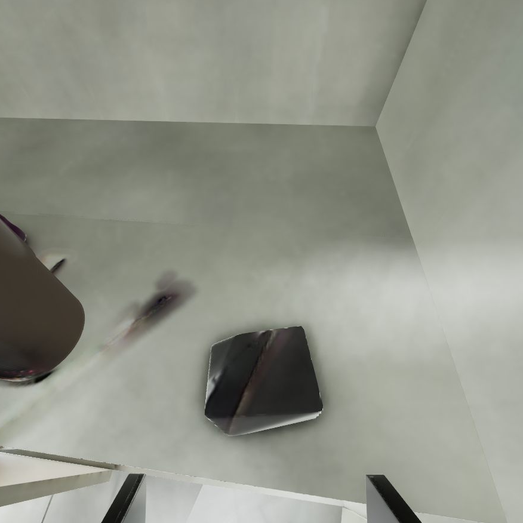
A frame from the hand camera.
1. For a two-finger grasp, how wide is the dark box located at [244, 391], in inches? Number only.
3
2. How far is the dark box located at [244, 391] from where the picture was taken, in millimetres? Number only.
183
